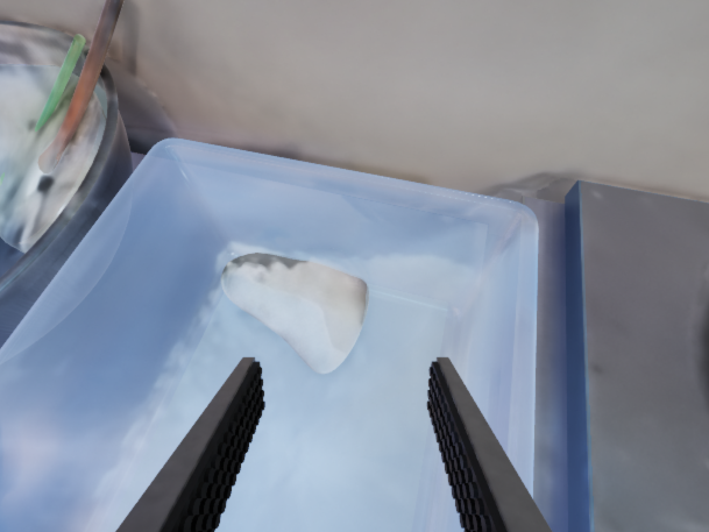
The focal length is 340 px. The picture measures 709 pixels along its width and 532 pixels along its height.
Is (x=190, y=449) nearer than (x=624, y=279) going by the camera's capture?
Yes

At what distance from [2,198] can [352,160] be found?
37.3cm

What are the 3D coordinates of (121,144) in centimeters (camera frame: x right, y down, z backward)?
(-20.2, -10.5, -30.0)

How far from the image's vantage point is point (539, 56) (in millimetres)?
247

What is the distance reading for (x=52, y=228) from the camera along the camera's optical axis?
22.8 cm

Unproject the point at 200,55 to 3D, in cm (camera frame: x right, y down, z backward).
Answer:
(-14.6, -20.0, -32.8)

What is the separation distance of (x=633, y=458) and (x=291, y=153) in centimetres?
40.6

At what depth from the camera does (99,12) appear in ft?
1.046

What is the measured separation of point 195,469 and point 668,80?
1.146 feet

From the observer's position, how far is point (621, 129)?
0.275m

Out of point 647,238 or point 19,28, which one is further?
point 19,28

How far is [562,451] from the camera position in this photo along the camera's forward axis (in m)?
0.228

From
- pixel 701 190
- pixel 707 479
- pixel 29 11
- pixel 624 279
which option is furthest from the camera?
pixel 29 11

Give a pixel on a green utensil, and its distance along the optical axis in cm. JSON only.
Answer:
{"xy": [71, 56], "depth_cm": 31.8}

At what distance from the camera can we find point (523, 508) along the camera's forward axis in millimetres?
68

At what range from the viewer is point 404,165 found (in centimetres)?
37.6

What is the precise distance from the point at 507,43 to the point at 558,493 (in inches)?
12.16

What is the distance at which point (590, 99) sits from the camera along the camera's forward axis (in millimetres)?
262
